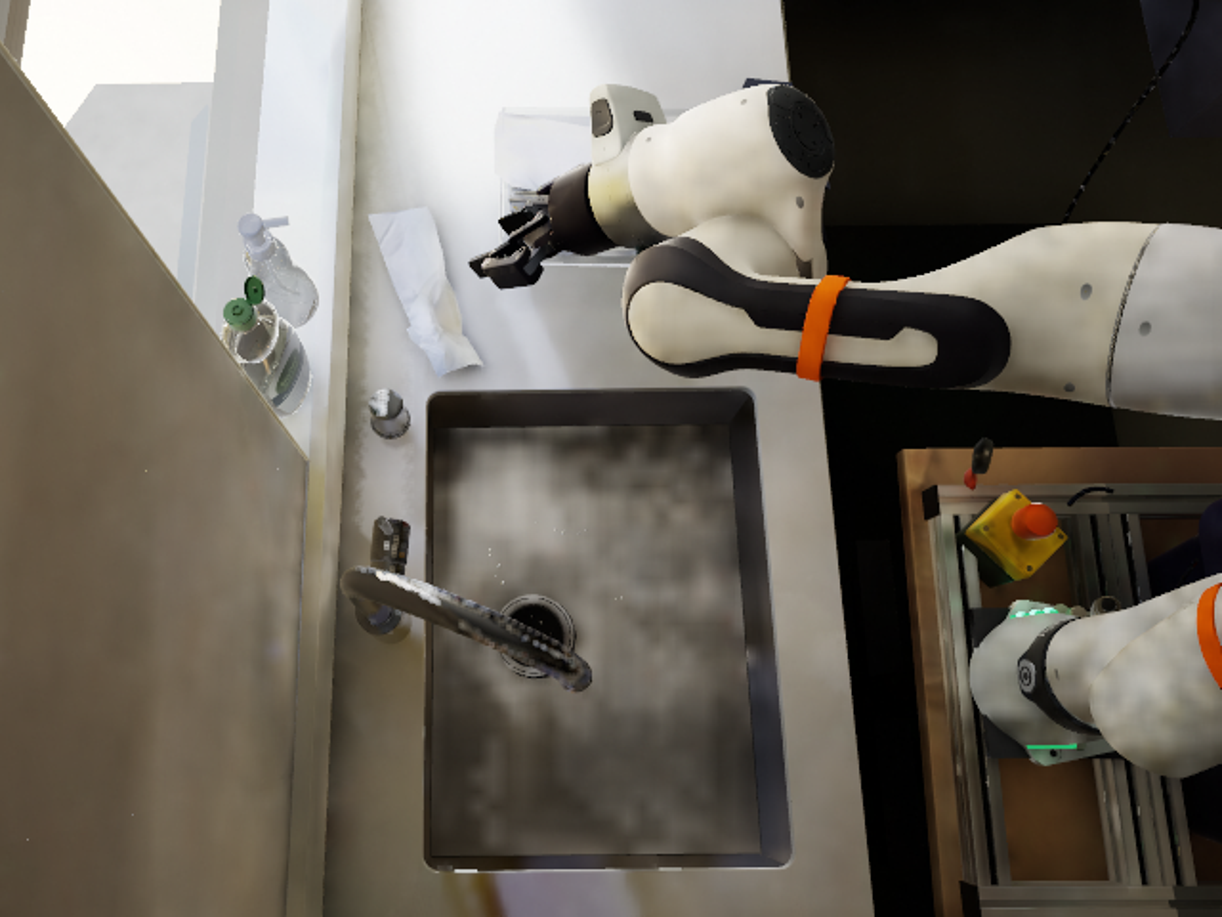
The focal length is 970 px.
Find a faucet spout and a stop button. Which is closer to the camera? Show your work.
Faucet spout: at (373, 598), depth ≈ 79.4 cm
Stop button: at (1026, 532), depth ≈ 109.1 cm
Compare the depths: 79.4 < 109.1
Closer: faucet spout
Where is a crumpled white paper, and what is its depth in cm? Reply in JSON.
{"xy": [422, 258], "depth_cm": 123.0}
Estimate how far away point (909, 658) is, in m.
1.95
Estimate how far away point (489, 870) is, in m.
1.07
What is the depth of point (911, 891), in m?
1.84
